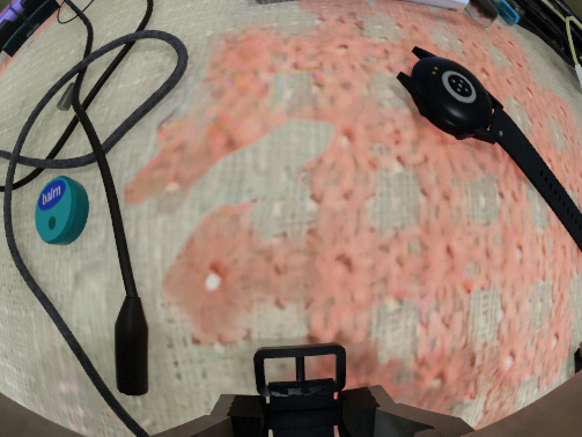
- the long grey braided cable seen at (83, 357) depth from viewpoint (cm): 8.1
- depth reading for the small teal balm tin seen at (52, 226) (cm): 8.3
- the small teal balm tin seen at (52, 226) to the black smartwatch seen at (437, 102) straight line (cm): 17.5
